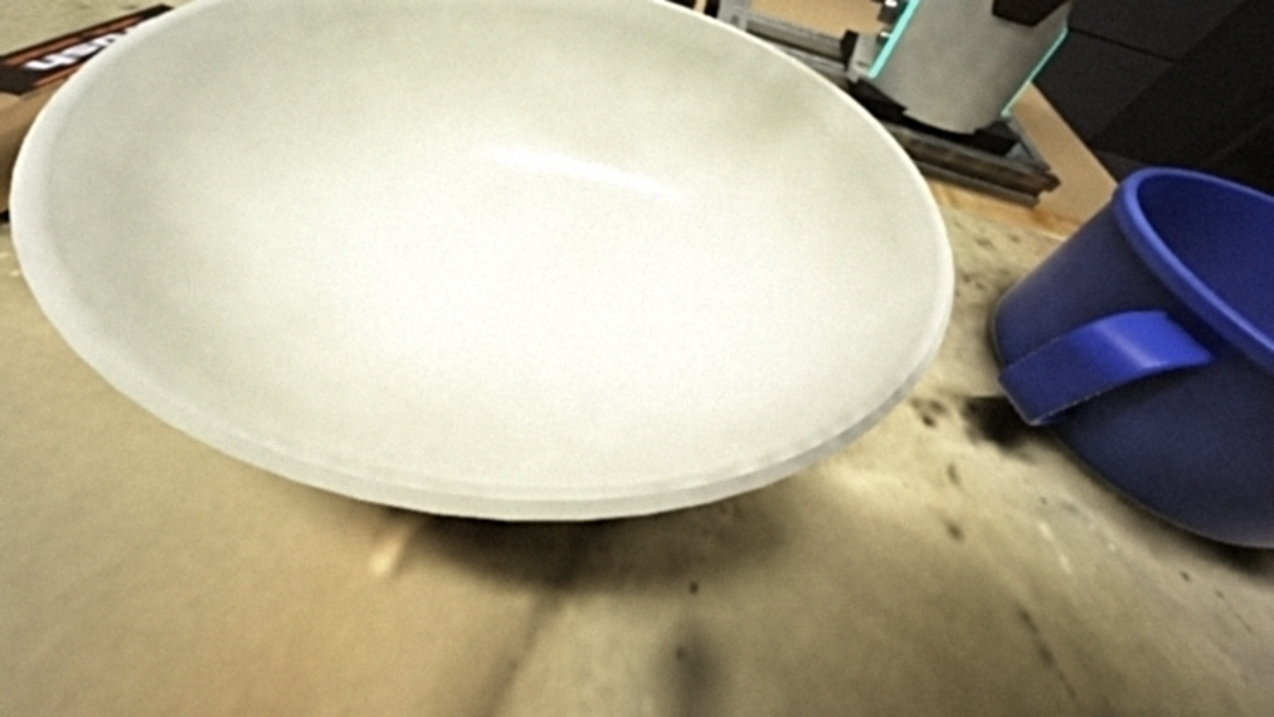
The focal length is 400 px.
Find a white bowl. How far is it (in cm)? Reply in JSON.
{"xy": [247, 206], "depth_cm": 7.4}
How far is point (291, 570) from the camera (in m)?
0.07
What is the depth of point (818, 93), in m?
0.10
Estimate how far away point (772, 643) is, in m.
0.08
